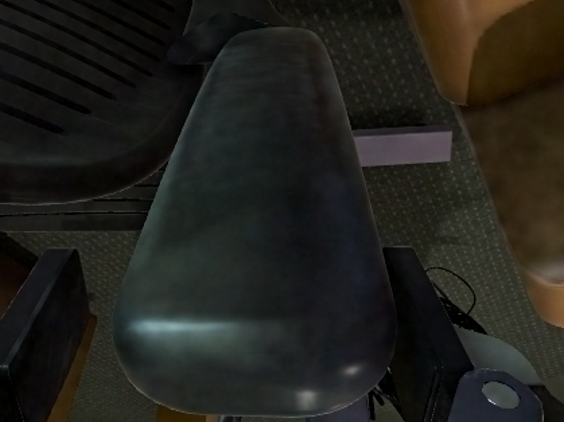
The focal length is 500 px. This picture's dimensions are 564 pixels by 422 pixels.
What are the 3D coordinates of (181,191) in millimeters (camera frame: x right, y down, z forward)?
(-24, -5, 117)

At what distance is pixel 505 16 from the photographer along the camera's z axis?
1.747 feet

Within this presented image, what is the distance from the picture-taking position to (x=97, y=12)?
287 millimetres

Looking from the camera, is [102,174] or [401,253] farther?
[102,174]

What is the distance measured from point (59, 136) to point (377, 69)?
97.4 centimetres

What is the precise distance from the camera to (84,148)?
16.7 centimetres

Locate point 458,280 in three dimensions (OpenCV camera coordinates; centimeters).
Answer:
(54.2, 21.4, 160.0)

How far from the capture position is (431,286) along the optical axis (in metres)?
0.10

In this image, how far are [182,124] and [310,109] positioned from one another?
0.319 feet

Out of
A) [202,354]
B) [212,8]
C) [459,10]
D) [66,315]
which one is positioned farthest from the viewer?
[459,10]

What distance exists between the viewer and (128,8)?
1.045ft

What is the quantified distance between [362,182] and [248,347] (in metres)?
0.06

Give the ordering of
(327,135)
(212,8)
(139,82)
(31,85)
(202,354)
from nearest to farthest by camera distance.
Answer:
(202,354) → (327,135) → (31,85) → (139,82) → (212,8)

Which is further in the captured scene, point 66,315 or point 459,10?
point 459,10

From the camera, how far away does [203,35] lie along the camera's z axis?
0.27 m

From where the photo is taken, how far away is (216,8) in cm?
32.6

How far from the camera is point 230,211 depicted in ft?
0.35

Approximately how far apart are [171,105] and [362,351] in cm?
18.4

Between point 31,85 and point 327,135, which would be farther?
point 31,85

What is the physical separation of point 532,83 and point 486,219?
0.87 m

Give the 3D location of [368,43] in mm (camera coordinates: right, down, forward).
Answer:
(172, -338, 1021)

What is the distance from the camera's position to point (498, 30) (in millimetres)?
543

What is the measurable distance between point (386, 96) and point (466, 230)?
0.53 meters
